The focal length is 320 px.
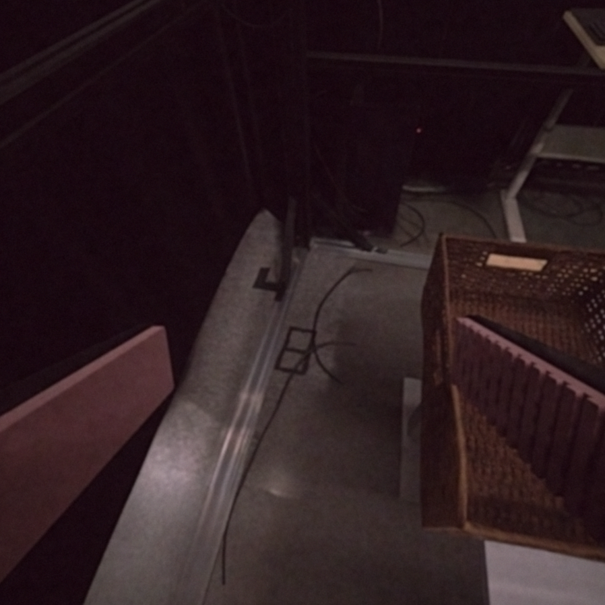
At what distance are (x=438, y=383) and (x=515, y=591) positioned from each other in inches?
8.98

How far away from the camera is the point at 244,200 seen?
157.2cm

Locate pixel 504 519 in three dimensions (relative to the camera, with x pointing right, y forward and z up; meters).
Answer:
(0.233, 0.354, -0.251)

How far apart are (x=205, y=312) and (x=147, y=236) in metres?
0.475

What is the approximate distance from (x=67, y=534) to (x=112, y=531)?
17.2 cm

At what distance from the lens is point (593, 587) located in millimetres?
322

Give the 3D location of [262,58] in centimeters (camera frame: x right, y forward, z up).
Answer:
(-13.4, 115.3, 82.0)

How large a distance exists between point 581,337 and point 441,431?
331mm

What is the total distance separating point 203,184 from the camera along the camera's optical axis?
1237 millimetres

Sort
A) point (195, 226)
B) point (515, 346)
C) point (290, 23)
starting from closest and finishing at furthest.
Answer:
1. point (515, 346)
2. point (290, 23)
3. point (195, 226)

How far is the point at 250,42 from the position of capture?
1.135 metres

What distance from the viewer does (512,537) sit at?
0.253 metres

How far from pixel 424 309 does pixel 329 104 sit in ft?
3.035

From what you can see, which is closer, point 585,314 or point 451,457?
point 451,457

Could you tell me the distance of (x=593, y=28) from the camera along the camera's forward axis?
105.1cm

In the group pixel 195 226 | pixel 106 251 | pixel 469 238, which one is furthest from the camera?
pixel 195 226

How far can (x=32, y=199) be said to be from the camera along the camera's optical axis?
610 mm

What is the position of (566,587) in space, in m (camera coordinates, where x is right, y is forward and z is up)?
(0.284, 0.324, -0.307)

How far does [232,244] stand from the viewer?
154.5 centimetres

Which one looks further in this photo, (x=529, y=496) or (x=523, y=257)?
(x=523, y=257)

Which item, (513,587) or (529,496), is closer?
(513,587)

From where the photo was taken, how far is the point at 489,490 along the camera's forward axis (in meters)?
0.375

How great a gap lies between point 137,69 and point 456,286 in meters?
0.933
